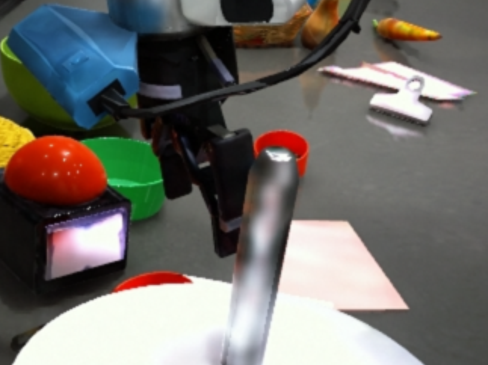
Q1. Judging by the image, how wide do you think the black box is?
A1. 12.2 centimetres

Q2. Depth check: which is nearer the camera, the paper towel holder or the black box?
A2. the paper towel holder

